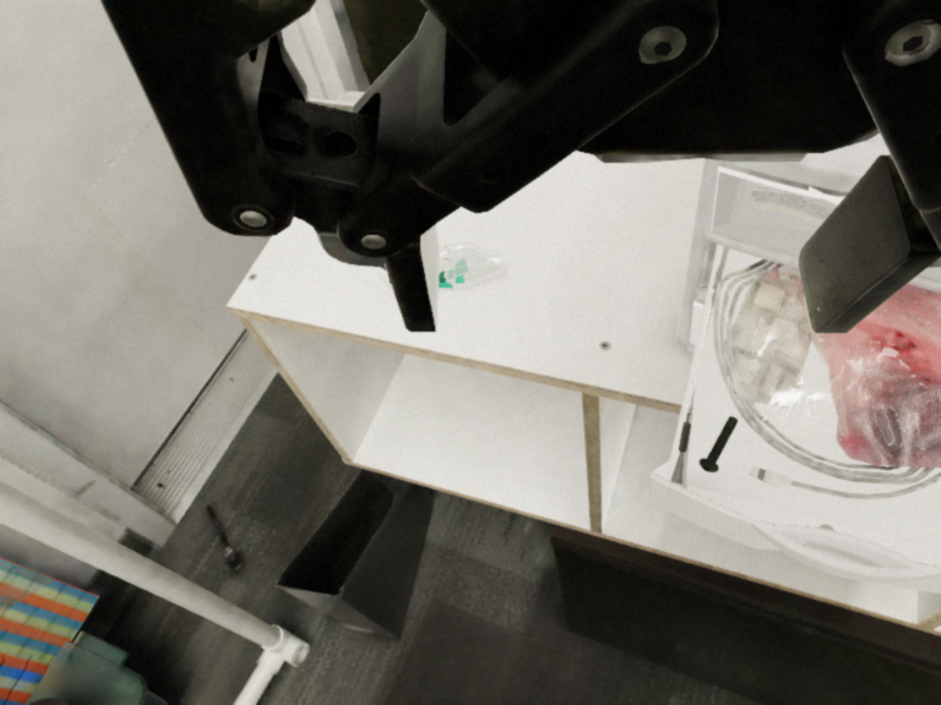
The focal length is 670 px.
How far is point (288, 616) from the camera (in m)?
1.211
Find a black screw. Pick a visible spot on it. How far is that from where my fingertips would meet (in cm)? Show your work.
Where the fingertips would meet: pixel (611, 321), depth: about 16.8 cm
Black screw: pixel (717, 452), depth: about 34.1 cm
Ahead = object depth - fingertip depth = 34.1 - 16.8 = 17.3 cm
Right of the fingertips: about 9.1 cm
Down from the fingertips: about 5.9 cm
Distance = sqrt(ahead^2 + right^2 + down^2) = sqrt(17.3^2 + 9.1^2 + 5.9^2) = 20.4 cm
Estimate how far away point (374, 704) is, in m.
1.107
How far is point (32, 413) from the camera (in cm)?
114.5
